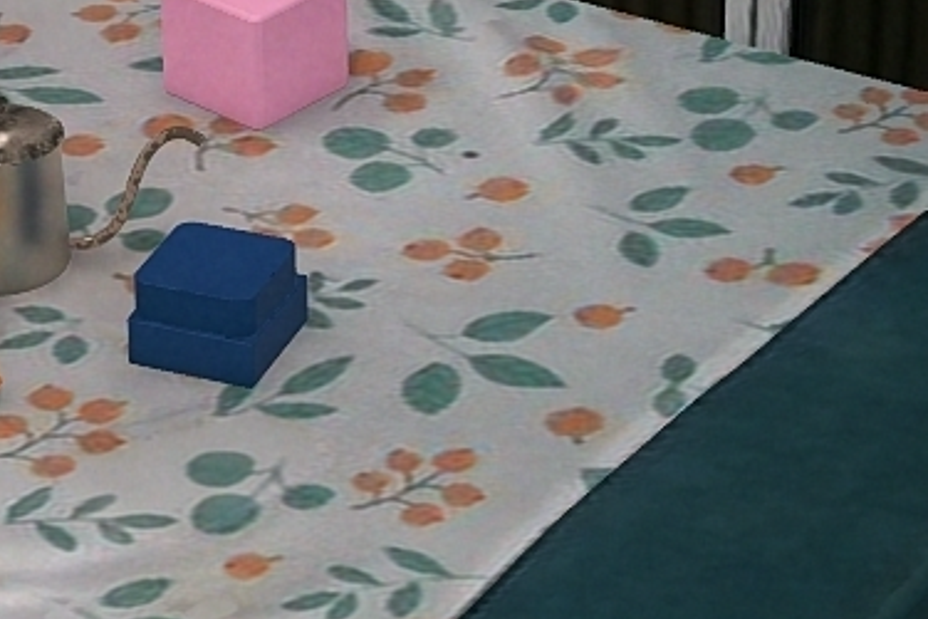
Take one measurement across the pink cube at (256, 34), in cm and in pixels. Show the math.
True span ≈ 9.6 cm
Edge pixels: (163, 38), (345, 31)
Span in pixels = √((345 - 163)² + (38 - 31)²) = 182 px
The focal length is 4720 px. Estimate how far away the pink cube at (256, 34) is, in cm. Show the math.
Depth = focal length × true span / span in pixels = 4720 × 9.6 / 182 = 249.0 cm
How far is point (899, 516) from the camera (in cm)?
212.7
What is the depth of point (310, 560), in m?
2.111
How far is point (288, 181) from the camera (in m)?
2.428
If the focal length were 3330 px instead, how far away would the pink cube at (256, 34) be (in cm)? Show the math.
Depth = focal length × true span / span in pixels = 3330 × 9.6 / 182 = 175.6 cm
